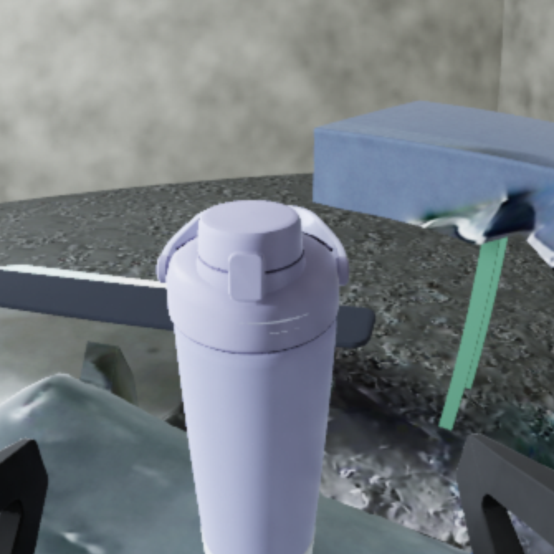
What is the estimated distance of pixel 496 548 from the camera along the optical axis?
0.086 m

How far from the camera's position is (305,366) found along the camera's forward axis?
7.19 inches

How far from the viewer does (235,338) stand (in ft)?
0.562

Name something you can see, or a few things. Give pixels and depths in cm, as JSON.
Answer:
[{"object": "lavender bottle lid", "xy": [258, 255], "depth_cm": 16.0}, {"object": "lavender water bottle", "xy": [234, 415], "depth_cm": 18.7}]

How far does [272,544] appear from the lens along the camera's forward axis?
0.231m

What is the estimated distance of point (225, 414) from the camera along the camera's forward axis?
0.188 m

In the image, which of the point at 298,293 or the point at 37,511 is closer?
the point at 37,511

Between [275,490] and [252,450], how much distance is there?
0.099 ft

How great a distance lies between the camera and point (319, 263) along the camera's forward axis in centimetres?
18.5

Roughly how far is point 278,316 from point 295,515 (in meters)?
0.120

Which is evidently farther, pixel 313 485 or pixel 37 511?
pixel 313 485

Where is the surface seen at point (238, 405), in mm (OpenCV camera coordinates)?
(-14, 49, 184)

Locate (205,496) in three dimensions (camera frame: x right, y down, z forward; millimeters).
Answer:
(-34, 109, 226)

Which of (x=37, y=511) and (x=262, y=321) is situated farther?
(x=262, y=321)

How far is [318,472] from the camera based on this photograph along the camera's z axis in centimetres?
22.9

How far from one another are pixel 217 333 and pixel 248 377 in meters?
0.021

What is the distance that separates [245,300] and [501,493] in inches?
4.05

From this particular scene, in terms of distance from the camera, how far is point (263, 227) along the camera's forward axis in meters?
0.163
